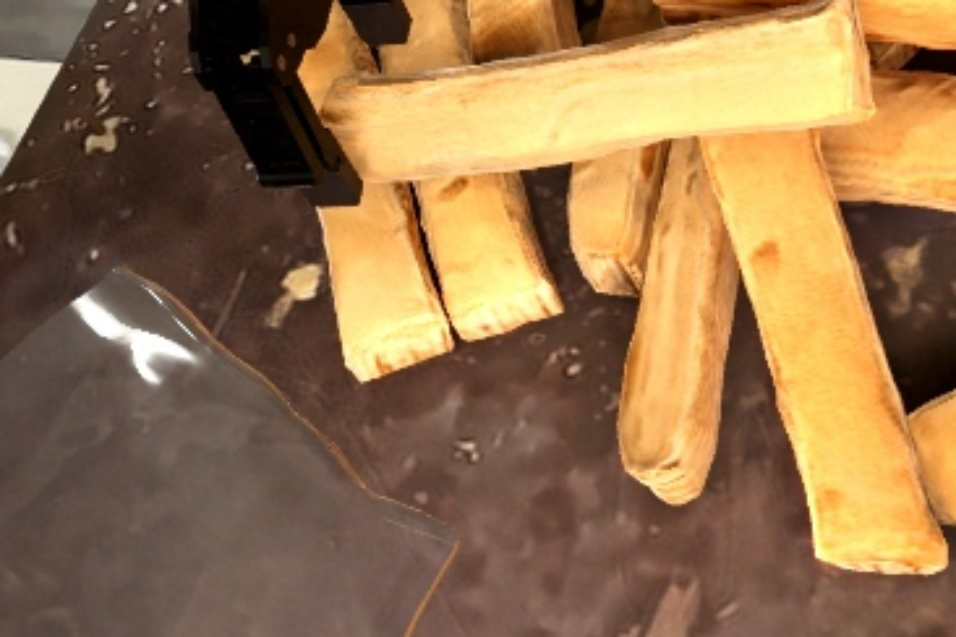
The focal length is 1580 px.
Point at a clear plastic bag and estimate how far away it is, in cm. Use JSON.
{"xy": [158, 599], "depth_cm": 46.6}
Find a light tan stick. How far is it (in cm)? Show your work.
Location: (526, 105)
Endpoints: (587, 47), (605, 154)
Size in the image = √((605 - 587)² + (154 - 47)²) = 109 px
Actual size ≈ 3.3 cm
Distance = focal length × actual size / size in the image = 1580 × 3.3 / 109 = 47.8 cm
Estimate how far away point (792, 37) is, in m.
0.456
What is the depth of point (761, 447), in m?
0.500
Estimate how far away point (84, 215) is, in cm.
59.1
